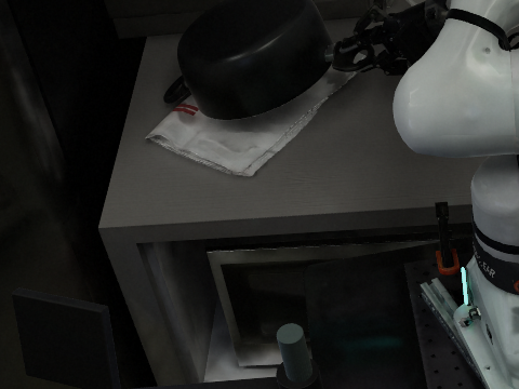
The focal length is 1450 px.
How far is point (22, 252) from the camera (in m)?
2.356
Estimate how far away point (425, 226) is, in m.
2.275
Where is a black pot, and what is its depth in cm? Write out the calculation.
Position in the image: (292, 36)
Opposite edges: (178, 59), (373, 59)
Size in the image = 373 - 178 = 195 px
Real size ≈ 30.4 cm
Distance = focal length * real size / size in the image = 1450 * 30.4 / 195 = 226.1 cm
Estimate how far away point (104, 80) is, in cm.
254.4
